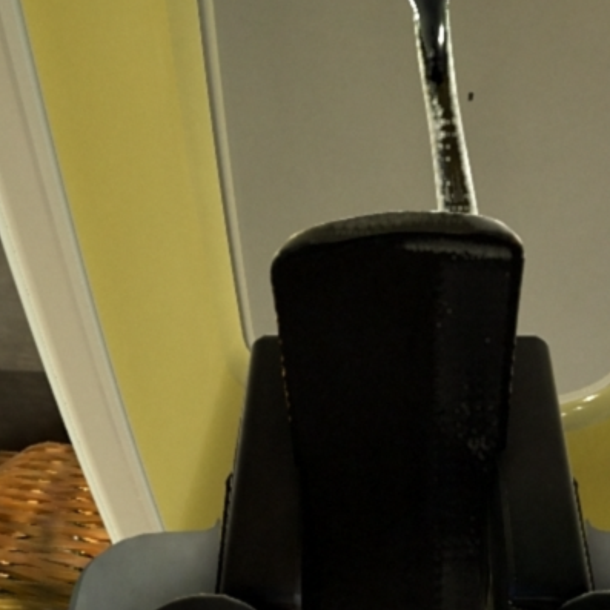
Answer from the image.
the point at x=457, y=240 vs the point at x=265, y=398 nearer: point at x=457, y=240
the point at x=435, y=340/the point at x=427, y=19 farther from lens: point at x=427, y=19
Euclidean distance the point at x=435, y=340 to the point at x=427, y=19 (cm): 10
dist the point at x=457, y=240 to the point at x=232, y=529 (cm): 3
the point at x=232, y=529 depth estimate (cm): 10
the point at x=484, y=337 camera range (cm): 10
